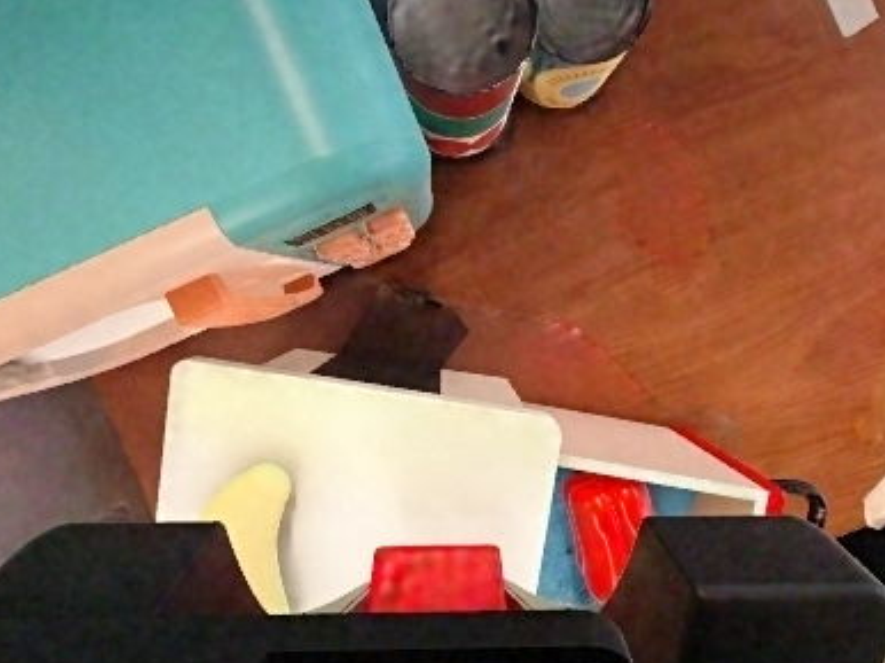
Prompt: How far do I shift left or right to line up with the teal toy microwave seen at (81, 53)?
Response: Left by 92 mm.

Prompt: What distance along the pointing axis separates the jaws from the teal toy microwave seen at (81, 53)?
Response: 24 mm.

